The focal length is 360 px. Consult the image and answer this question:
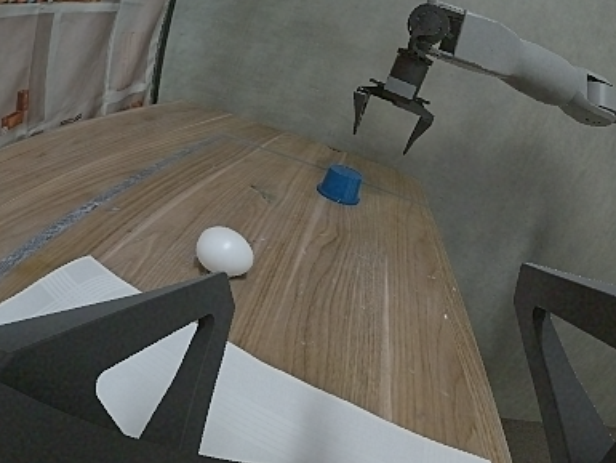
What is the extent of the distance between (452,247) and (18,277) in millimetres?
1029

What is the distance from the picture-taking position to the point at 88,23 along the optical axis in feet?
1.65

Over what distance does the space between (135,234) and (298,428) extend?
0.854 ft

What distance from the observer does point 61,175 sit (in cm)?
40.9

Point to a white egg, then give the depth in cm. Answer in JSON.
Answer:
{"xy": [210, 249], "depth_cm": 31.8}

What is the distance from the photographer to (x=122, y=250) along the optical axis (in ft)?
1.07

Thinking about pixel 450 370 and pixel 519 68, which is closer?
pixel 450 370

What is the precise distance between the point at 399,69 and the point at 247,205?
1.028ft

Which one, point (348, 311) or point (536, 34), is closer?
point (348, 311)

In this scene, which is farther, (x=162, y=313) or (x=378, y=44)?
(x=378, y=44)

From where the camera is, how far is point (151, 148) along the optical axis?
577 millimetres

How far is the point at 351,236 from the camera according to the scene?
0.50 m

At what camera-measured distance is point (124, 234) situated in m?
0.35

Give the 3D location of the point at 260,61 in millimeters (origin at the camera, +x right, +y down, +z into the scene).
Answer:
(-147, -456, 894)

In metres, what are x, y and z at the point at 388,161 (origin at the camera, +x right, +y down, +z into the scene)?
(0.215, -0.194, 0.940)

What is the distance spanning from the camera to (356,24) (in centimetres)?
81.0

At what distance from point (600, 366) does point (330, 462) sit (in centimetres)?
160.0

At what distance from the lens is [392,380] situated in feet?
0.91
